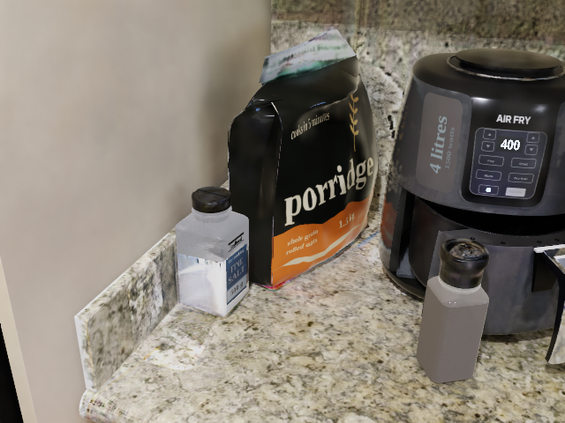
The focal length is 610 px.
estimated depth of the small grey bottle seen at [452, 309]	27.0 inches
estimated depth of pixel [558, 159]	29.3 inches
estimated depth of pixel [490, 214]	37.0 inches
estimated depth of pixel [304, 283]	36.5 inches
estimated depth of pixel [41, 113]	22.4 inches
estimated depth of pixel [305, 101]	33.6 inches
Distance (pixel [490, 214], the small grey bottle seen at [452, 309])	12.0 inches
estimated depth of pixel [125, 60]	26.8 inches
